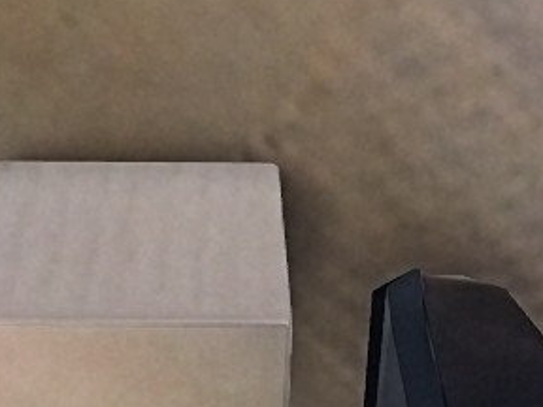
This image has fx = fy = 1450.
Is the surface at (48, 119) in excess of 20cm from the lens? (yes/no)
No
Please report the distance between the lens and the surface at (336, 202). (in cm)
15.6cm
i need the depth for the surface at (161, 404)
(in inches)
5.2in
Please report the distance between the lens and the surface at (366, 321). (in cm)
16.4cm
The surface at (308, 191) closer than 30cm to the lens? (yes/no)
Yes
